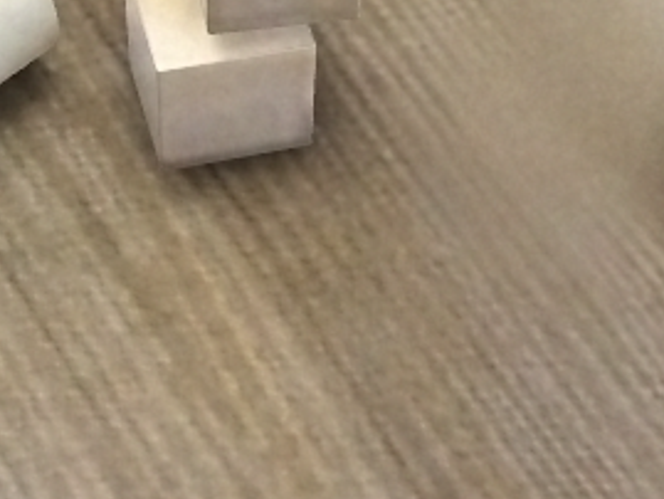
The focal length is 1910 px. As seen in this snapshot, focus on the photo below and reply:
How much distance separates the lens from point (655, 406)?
0.357 meters

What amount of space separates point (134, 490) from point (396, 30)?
4.89 inches

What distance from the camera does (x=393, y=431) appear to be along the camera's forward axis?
0.352 meters

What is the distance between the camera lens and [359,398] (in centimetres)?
35.6

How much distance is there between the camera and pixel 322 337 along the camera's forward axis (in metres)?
0.364

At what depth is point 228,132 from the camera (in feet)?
1.251

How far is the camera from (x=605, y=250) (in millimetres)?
379

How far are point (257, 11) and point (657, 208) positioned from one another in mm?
90

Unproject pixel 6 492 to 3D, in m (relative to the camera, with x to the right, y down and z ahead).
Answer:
(-0.057, 0.043, 0.341)

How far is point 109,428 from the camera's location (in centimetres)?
35.0

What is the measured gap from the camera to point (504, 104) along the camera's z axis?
402mm

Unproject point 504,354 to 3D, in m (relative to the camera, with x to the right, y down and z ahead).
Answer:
(0.033, 0.020, 0.363)

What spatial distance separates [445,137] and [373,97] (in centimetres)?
1.8

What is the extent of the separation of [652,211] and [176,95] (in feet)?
0.322

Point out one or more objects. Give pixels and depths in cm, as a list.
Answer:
- light wooden cube [181, 100]: 37.0 cm
